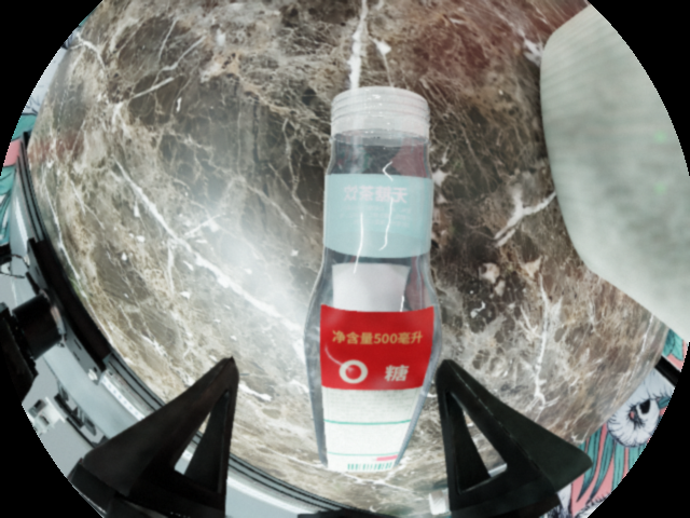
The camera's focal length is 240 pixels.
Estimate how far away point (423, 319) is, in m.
0.080
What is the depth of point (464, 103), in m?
0.103
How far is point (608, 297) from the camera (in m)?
0.134
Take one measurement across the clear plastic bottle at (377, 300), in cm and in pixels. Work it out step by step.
True size ~ 4.8 cm
Edges: (309, 300), (438, 300)
Size in the image = 438 - 309 = 129 px
